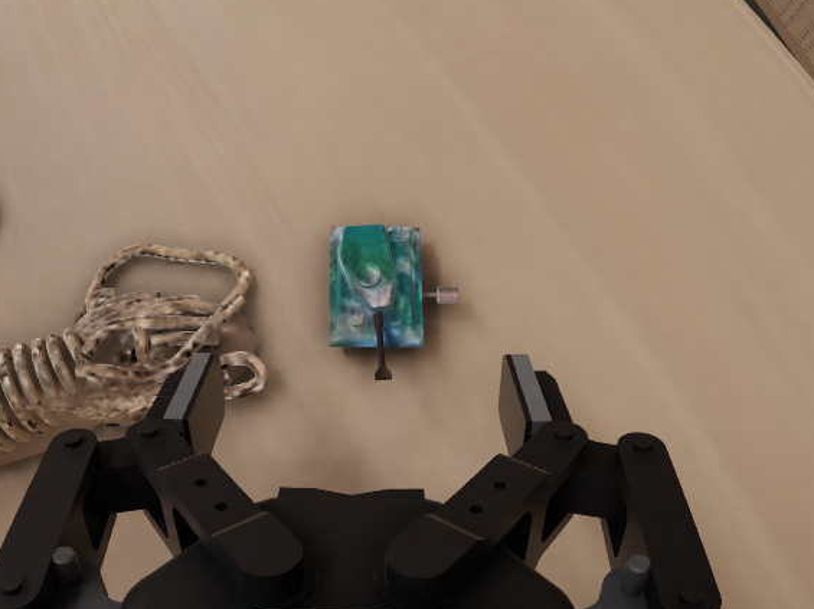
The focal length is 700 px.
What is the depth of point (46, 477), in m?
0.138
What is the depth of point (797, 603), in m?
0.231
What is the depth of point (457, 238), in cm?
28.5
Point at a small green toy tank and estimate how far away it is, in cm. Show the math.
Pixel: (389, 272)
Edge pixels: (330, 301), (456, 303)
Apparent size = √((456 - 330)² + (303 - 301)²) = 126 px
Real size ≈ 4.7 cm
Distance = focal length · real size / apparent size = 700 · 4.7 / 126 = 26.1 cm
